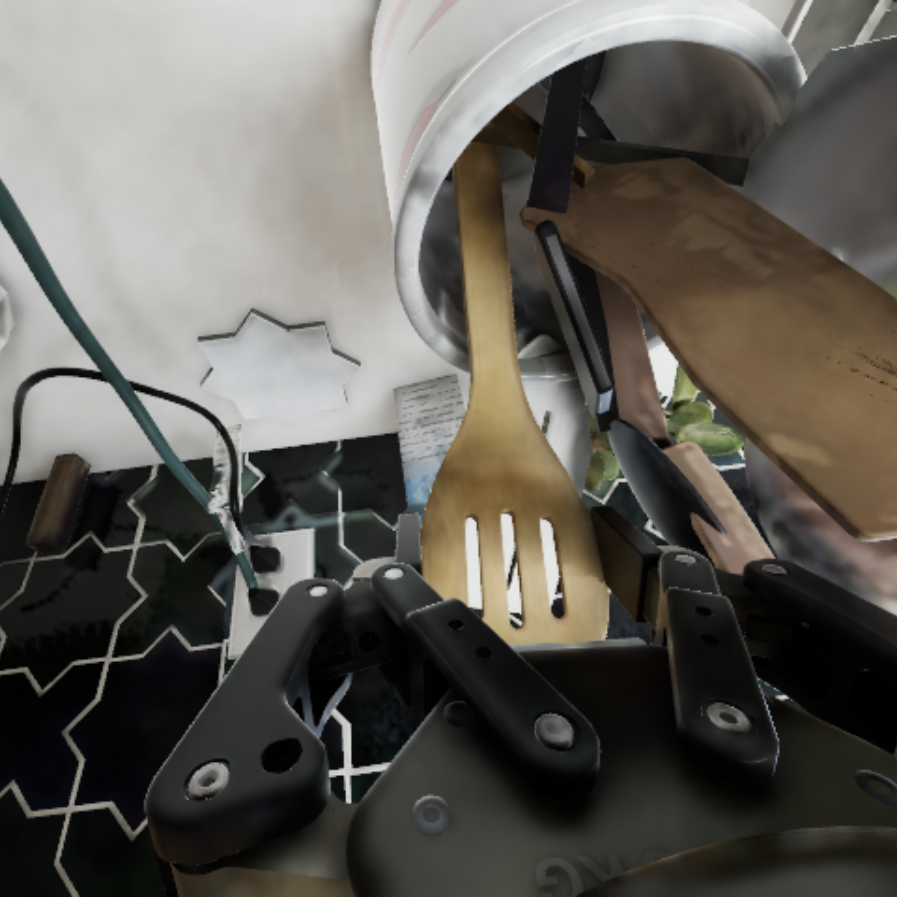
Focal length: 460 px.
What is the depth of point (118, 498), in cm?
51.0
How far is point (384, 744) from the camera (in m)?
0.37
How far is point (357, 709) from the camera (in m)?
0.38
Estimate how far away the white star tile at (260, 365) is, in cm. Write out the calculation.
Physical size ≈ 12.3 cm
Edge pixels: (205, 355), (345, 382)
Size in pixels = sqrt((345 - 205)^2 + (382 - 355)^2) = 143 px
Depth = focal length * physical size / size in pixels = 460 * 12.3 / 143 = 39.6 cm
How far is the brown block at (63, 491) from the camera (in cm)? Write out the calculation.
Physical size ≈ 10.5 cm
Edge pixels: (42, 552), (77, 454)
Size in pixels = sqrt((77 - 42)^2 + (552 - 454)^2) = 104 px
Depth = focal length * physical size / size in pixels = 460 * 10.5 / 104 = 46.4 cm
